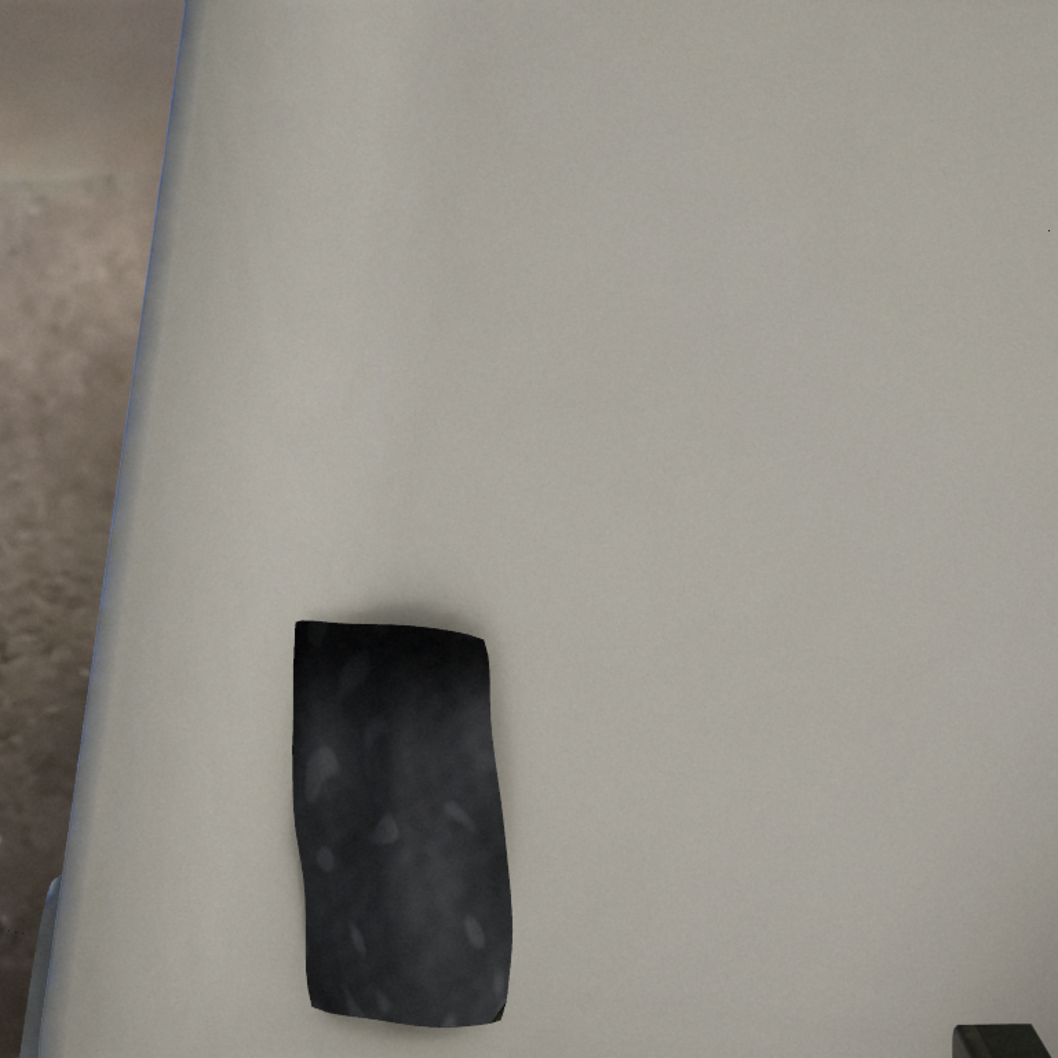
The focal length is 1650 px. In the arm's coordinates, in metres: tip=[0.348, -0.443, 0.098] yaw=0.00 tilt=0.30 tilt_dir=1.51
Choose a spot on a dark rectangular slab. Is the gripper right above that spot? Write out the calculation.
Dark rectangular slab: at (383, 823)
Spot straight below the gripper: (517, 942)
Error right in the picture ~ -0.021 m
Error up in the picture ~ 0.019 m
Picture right, in the arm's axes = (cos(yaw), sin(yaw)) = (cos(0.00), sin(0.00)) = (1.000, 0.000)
Picture up, in the arm's axes = (-sin(yaw), cos(yaw)) = (0.000, 1.000)
Move = error right * picture right + error up * picture up = -0.021 * (1.000, 0.000) + 0.019 * (0.000, 1.000) = (-0.021, 0.019) m
Target = tip + move = (0.348, -0.443) + (-0.021, 0.019) = (0.327, -0.424) m
Length of the move = sqrt((-0.021)**2 + 0.019**2) = 0.028 m
Lined up (within 0.02 m)? 0.028 >= 0.02, so no
